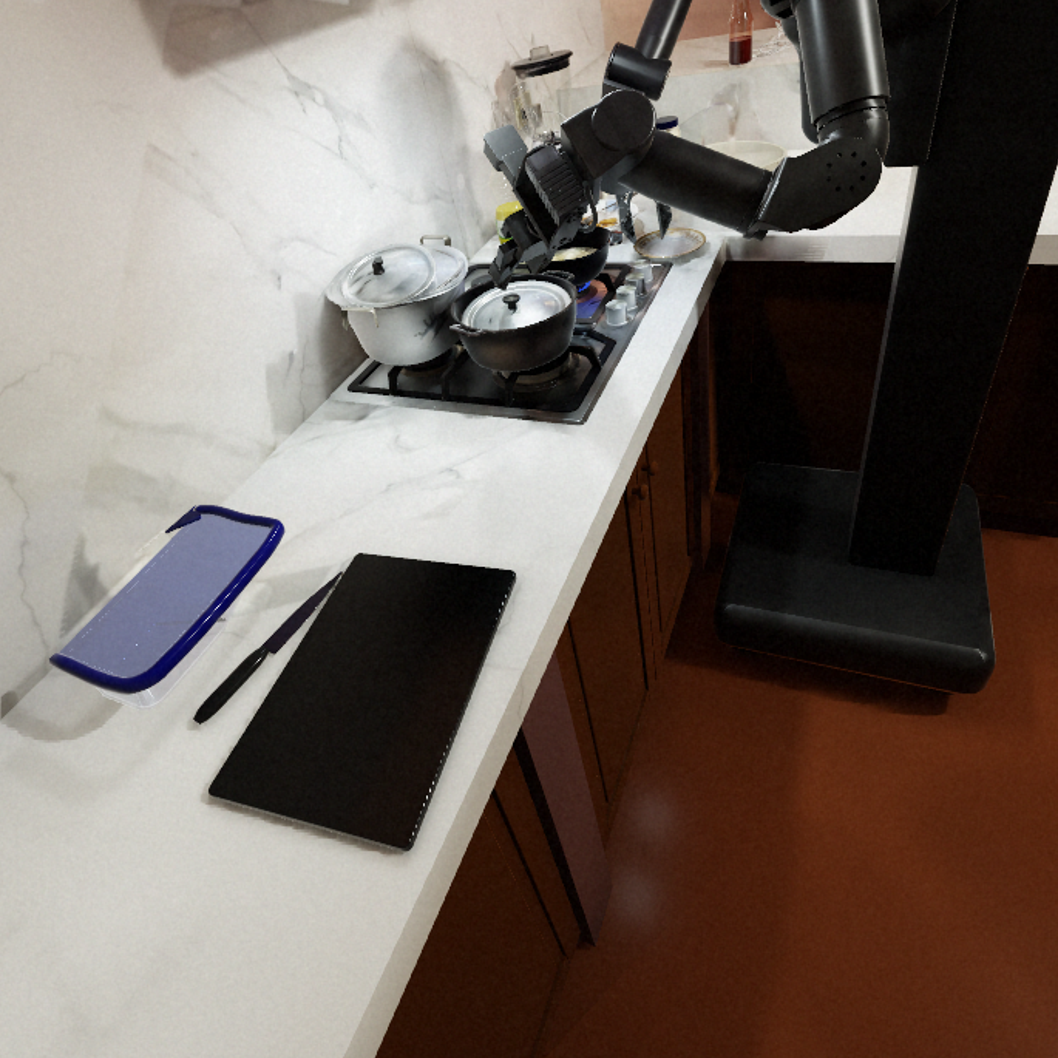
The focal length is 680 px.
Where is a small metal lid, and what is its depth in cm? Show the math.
Position in the image: (396, 277)
Edge pixels: (343, 291), (433, 261)
Size in the image = √((433 − 343)² + (291 − 261)²) = 95 px
True size ≈ 16.2 cm
Depth = focal length × true size / size in the image = 680 × 16.2 / 95 = 116.0 cm
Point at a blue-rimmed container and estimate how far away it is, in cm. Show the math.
Position in the image: (110, 652)
Edge pixels: (97, 690), (255, 516)
Size in the image = √((255 − 97)² + (690 − 516)²) = 235 px
True size ≈ 26.4 cm
Depth = focal length × true size / size in the image = 680 × 26.4 / 235 = 76.4 cm
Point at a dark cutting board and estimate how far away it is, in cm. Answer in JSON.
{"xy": [369, 780], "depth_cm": 65.7}
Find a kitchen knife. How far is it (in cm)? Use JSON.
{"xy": [237, 674], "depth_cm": 78.4}
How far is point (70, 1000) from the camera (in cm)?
56.7
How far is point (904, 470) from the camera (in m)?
1.386
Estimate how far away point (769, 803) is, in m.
1.431
